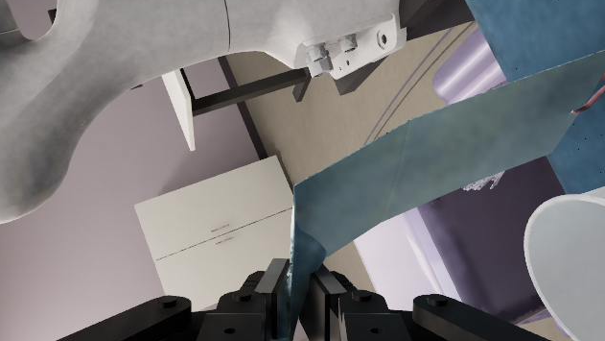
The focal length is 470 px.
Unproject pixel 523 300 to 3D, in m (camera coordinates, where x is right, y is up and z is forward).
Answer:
(0.204, -0.120, 0.437)

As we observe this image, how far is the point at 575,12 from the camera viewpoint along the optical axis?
25.9cm

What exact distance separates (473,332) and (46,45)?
30.5 cm

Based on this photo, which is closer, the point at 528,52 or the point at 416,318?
the point at 416,318

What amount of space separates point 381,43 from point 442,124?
247 millimetres

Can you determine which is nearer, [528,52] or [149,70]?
[528,52]

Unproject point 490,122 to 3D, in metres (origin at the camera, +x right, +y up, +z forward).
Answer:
(0.080, 0.020, 0.202)

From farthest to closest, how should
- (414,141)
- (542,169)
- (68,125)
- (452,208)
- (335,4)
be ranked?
(542,169) > (452,208) > (335,4) > (68,125) > (414,141)

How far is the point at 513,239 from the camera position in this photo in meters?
0.45

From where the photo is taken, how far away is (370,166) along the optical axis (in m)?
0.18

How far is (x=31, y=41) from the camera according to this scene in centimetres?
32.1

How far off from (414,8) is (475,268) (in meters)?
0.24

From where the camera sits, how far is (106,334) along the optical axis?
99 millimetres

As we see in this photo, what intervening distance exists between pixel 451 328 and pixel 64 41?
291 mm

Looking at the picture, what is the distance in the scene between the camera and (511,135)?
0.720 ft

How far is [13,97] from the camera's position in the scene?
11.56 inches

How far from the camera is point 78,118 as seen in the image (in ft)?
1.08
